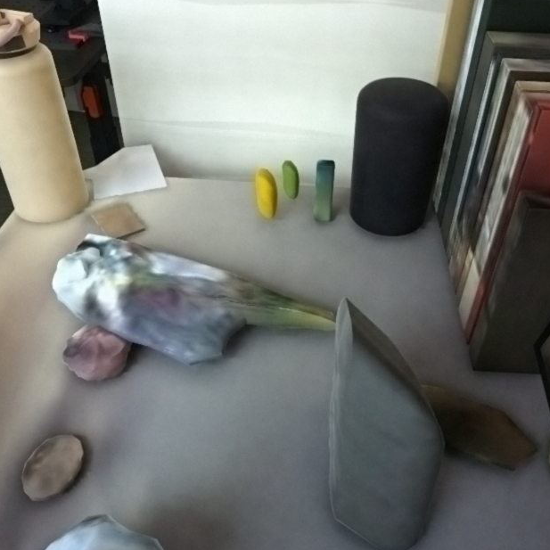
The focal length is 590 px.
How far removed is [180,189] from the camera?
0.808m

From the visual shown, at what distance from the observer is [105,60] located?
2.364m

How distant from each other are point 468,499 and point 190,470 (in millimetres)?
230

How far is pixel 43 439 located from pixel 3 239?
306mm

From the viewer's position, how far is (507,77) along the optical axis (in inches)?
19.77

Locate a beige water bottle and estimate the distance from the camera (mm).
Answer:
[8, 80], 620 mm

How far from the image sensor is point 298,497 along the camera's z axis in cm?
48.1

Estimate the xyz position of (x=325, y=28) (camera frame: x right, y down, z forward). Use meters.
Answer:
(0.067, -0.325, 0.759)

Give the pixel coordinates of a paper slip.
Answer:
(135,167)

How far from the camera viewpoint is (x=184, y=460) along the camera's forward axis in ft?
1.661

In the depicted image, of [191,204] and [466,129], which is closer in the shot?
[466,129]

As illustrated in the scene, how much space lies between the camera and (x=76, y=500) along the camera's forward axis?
1.579ft

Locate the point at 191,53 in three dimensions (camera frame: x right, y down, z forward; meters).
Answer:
(-0.116, -0.307, 0.803)

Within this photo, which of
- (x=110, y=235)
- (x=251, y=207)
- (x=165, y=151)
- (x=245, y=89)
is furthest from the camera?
(x=165, y=151)

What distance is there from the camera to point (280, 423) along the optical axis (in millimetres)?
532

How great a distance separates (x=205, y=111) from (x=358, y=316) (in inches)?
21.17

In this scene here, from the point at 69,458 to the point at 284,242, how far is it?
1.141 ft

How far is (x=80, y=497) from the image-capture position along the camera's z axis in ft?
1.584

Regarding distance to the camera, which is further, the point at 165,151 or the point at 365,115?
the point at 165,151

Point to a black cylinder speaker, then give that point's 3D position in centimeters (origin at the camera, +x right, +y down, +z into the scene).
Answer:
[383,157], at (12.3, -13.3, 65.2)
